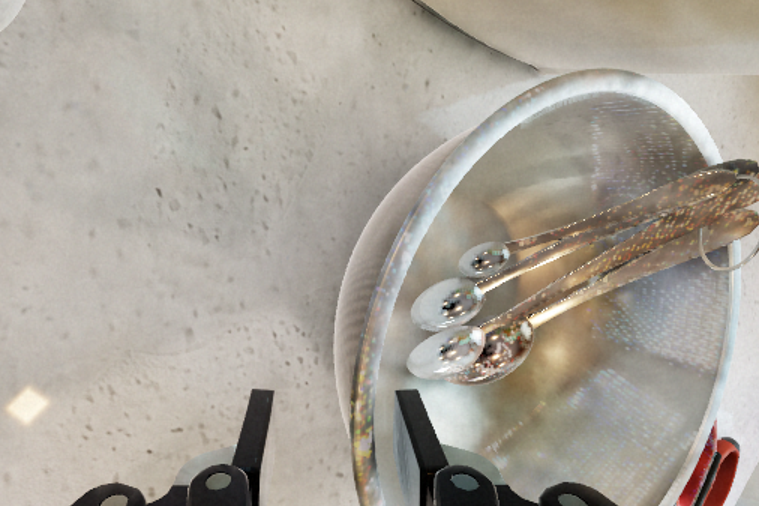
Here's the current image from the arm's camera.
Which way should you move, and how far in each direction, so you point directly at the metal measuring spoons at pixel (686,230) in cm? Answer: Right 14.6 cm; up 4.7 cm.
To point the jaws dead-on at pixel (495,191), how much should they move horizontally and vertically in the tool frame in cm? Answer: Right 8.2 cm; up 6.0 cm.
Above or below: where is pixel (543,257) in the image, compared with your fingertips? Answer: Above.
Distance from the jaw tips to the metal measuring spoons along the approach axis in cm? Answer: Roughly 6.1 cm.
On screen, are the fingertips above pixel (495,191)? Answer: No.
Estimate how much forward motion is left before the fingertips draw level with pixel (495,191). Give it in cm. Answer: Roughly 10.1 cm.
